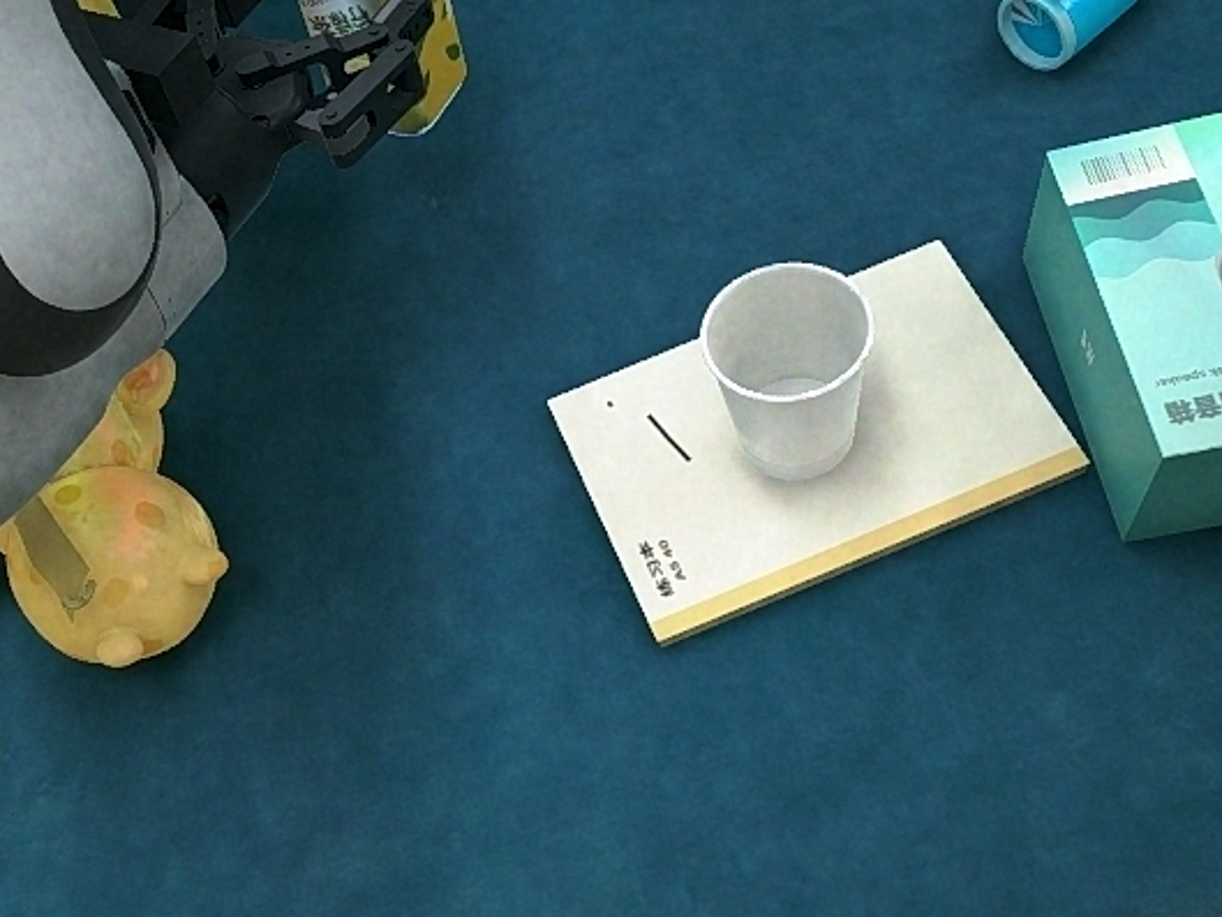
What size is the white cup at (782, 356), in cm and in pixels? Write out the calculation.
Actual size ≈ 9.6 cm
Opposite edges: (758, 471), (802, 263)
Apparent size = √((802 - 758)² + (471 - 263)²) = 213 px
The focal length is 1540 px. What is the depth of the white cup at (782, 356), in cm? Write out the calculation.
Distance = focal length × actual size / apparent size = 1540 × 9.6 / 213 = 69.4 cm
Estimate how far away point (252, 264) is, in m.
0.85
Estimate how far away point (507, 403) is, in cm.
77.0
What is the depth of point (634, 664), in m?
0.68
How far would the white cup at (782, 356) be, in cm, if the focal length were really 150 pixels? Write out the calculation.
Distance = focal length × actual size / apparent size = 150 × 9.6 / 213 = 6.8 cm
